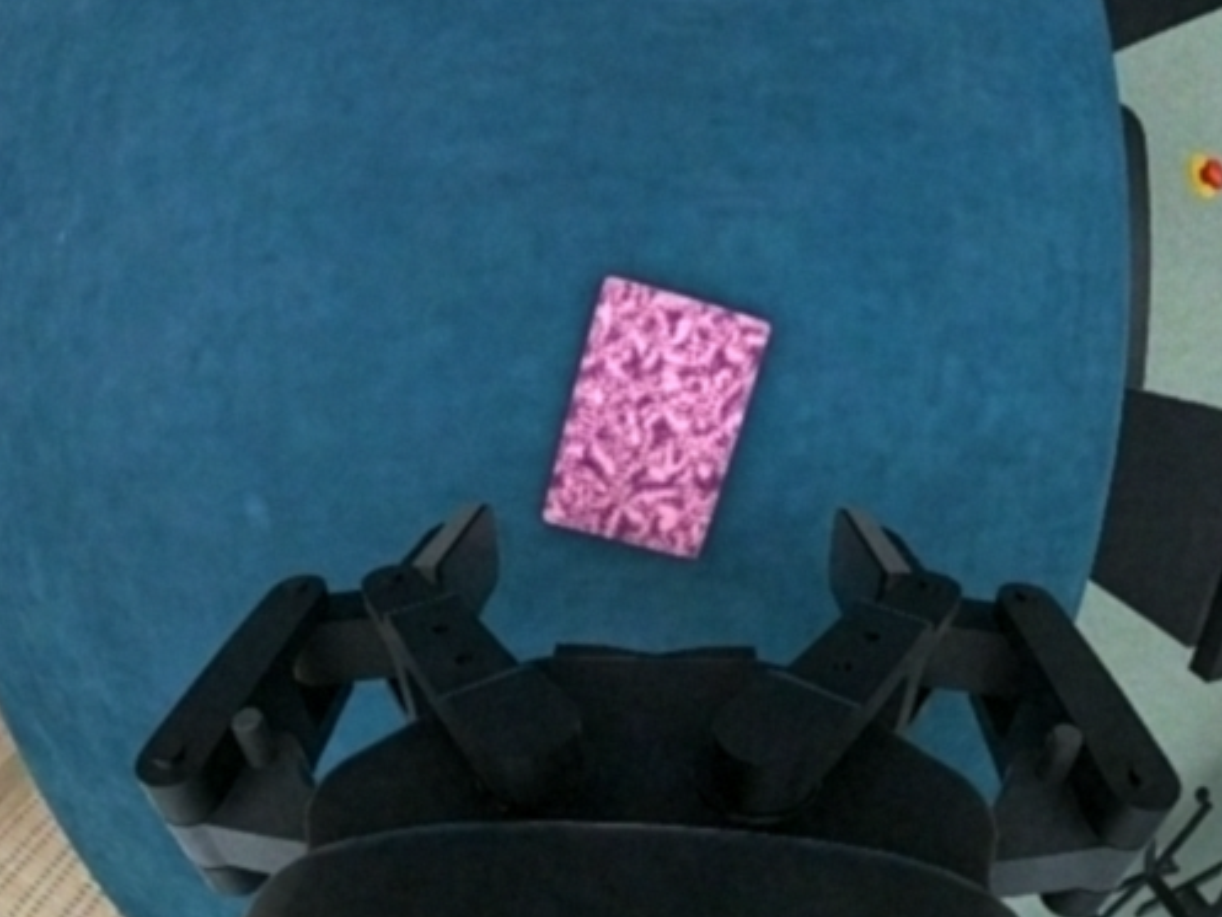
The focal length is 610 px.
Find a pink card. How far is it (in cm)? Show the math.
Pixel: (645, 478)
Edges: (621, 540), (689, 297)
Size in pixels = sqrt((689 - 621)^2 + (540 - 297)^2) = 252 px
Real size ≈ 8.7 cm
Distance = focal length * real size / size in pixels = 610 * 8.7 / 252 = 21.1 cm
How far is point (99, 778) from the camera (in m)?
0.257
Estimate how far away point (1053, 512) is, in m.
0.226
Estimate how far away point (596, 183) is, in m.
0.189
